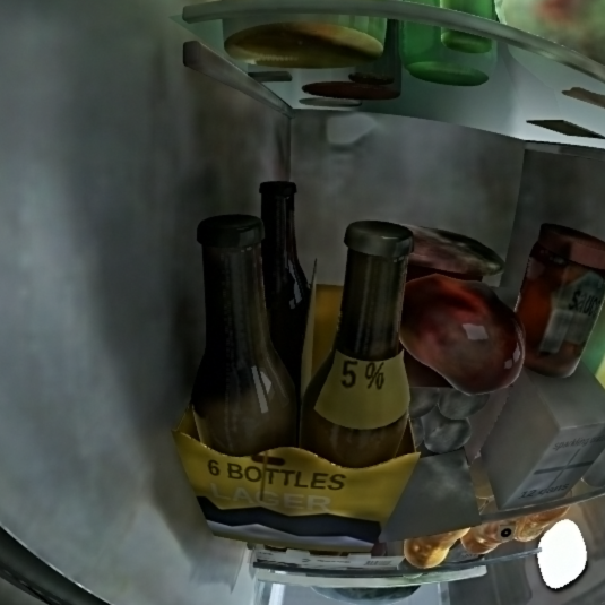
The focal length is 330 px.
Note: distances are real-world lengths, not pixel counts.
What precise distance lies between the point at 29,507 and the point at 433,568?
1.454 ft

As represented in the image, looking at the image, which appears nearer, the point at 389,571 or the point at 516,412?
the point at 516,412

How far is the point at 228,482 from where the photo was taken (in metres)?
0.168

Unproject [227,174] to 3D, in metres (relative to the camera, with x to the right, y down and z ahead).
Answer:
(-0.051, -0.087, 0.214)

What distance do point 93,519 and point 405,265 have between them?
0.157 meters

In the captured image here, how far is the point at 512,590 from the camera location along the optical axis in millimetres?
316

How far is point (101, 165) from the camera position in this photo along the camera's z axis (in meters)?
0.085

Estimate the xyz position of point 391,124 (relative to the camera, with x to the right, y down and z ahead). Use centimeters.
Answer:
(14.7, -28.9, 47.9)

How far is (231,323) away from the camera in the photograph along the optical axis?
13.9 centimetres

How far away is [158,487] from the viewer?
136mm

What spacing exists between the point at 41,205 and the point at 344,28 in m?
0.139

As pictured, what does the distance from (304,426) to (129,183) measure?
139 mm

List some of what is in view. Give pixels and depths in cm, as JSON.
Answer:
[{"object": "beer bottle", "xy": [253, 409], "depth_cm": 15.0}]

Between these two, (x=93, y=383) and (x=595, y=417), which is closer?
(x=93, y=383)

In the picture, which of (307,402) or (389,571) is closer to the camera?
(307,402)

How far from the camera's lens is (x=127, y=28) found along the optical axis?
0.076 metres

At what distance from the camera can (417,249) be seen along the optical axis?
0.252 metres

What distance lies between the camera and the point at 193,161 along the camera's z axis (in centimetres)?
15.6
